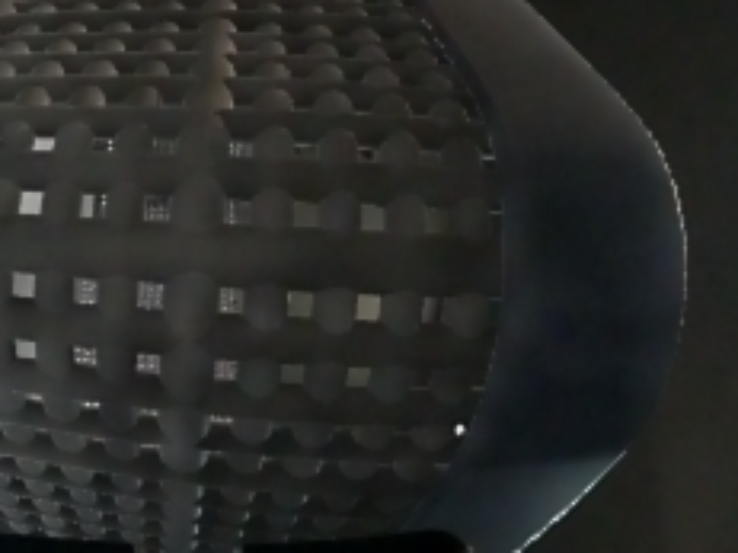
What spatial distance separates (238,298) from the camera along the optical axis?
1.271ft

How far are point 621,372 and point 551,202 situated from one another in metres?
0.015

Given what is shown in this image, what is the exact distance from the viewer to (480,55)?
0.181 ft

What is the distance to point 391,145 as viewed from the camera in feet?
0.152

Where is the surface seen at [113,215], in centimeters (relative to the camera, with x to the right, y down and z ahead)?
(-1.9, -0.4, 4.1)

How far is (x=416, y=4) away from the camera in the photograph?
0.065 metres

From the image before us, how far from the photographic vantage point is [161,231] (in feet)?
0.134

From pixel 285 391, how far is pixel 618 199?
0.031 metres

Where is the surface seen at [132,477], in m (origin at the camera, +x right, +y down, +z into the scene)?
(-0.022, 0.020, 0.052)

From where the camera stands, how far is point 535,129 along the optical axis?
0.048 m

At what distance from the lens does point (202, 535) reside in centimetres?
6.2

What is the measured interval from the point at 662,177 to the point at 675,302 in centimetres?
1.1

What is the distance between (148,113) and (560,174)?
0.033 meters

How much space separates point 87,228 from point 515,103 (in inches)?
1.44

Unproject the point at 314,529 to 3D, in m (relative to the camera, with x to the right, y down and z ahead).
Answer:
(-0.005, 0.027, 0.061)

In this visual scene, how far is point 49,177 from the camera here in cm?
4.0

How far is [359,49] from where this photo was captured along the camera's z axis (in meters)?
0.057

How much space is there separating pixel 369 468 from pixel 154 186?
0.030 metres
